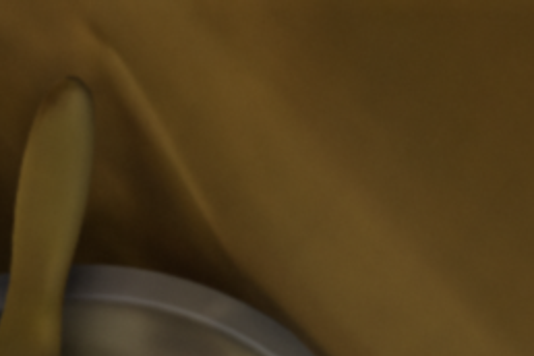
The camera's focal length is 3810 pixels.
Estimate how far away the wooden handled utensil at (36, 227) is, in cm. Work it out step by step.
Physical size ≈ 1.7 cm
Endpoints: (14, 223), (78, 235)
Size in pixels = √((78 − 14)² + (235 − 223)²) = 65 px
Distance = focal length × physical size ÷ size in pixels = 3810 × 1.7 ÷ 65 = 99.6 cm
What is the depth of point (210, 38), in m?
0.903
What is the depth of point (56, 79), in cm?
101.2
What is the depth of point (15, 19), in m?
1.004
